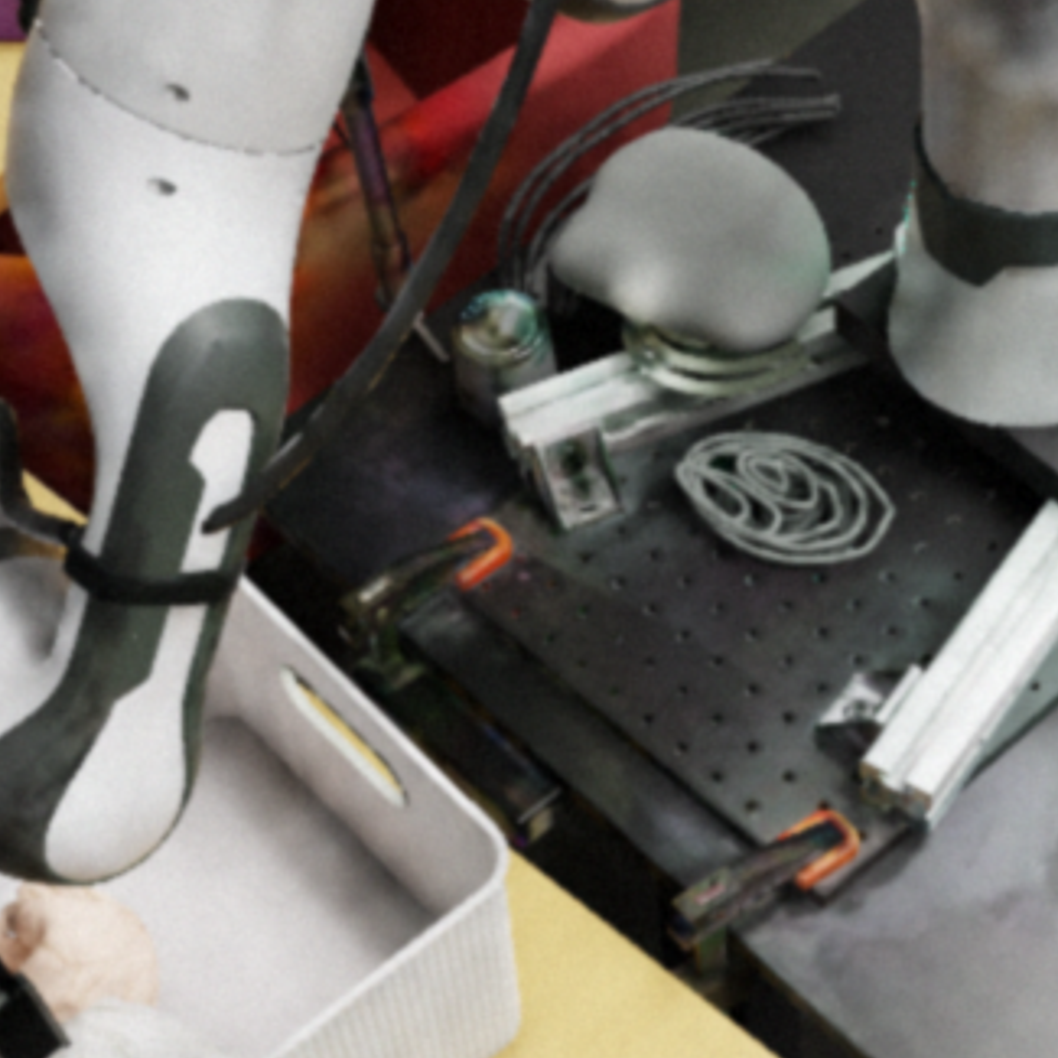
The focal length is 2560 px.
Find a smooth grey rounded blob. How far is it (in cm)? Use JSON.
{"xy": [740, 222], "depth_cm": 140.0}
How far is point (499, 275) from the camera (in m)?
1.52
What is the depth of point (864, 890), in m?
1.28
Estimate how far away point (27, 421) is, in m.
1.75
